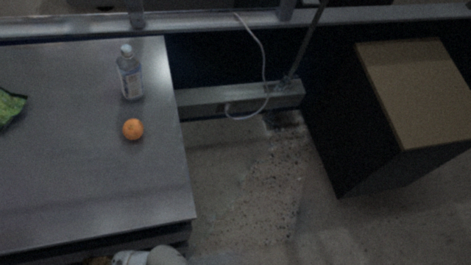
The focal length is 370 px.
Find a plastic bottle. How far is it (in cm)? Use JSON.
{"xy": [130, 71], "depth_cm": 96.4}
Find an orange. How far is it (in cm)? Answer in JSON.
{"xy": [136, 129], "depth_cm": 99.0}
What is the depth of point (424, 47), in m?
1.607
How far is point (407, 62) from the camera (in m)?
1.547
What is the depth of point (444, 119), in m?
1.432
